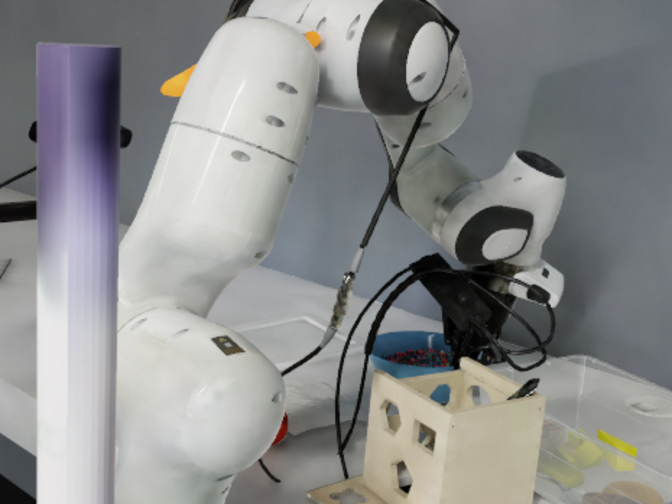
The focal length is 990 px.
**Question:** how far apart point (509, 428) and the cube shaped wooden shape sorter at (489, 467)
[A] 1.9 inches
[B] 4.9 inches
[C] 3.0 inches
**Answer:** A

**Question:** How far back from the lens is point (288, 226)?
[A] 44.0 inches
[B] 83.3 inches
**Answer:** B

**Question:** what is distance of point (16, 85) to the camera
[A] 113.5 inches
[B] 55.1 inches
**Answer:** A

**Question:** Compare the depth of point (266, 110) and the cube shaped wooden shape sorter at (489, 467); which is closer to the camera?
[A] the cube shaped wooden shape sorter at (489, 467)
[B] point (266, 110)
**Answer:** B

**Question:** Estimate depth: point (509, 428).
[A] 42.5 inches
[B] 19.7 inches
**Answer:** A

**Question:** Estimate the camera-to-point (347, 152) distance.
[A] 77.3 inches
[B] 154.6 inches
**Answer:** A

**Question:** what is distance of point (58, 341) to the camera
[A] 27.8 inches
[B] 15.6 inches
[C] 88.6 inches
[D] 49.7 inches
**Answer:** B

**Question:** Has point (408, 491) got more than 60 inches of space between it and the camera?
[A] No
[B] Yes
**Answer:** A

